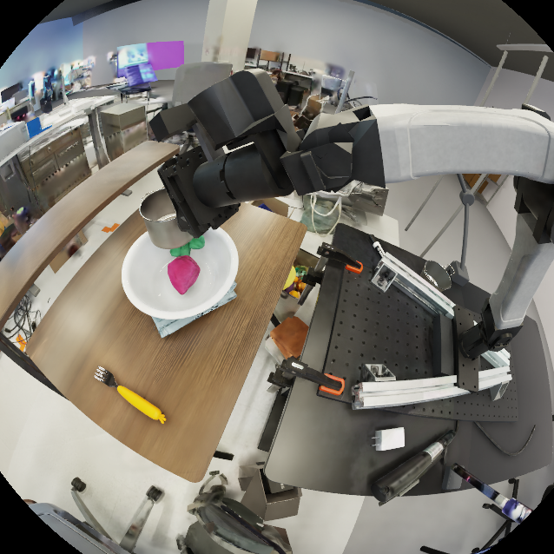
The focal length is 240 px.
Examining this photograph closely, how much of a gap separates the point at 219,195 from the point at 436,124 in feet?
0.677

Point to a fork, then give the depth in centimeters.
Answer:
(151, 410), 29.8 centimeters

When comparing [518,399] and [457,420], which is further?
[518,399]

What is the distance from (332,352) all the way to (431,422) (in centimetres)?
26.0

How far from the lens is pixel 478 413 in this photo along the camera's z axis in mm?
333

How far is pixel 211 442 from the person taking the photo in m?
0.304

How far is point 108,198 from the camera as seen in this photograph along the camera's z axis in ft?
1.289

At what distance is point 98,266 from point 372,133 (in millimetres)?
566

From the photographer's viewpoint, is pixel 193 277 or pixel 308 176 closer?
pixel 308 176

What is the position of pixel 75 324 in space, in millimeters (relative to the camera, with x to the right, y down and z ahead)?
(-405, 98, 354)

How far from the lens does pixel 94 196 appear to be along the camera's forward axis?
38.7 centimetres

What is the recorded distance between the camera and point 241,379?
377mm

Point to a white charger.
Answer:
[394, 441]

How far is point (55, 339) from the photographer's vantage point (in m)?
0.322

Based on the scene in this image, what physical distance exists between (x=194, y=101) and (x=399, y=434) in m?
0.506

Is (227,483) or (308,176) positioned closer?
(308,176)

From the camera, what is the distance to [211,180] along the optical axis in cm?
22.1

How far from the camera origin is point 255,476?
2.078 ft

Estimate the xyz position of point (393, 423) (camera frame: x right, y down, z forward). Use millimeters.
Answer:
(203, 260, 332)
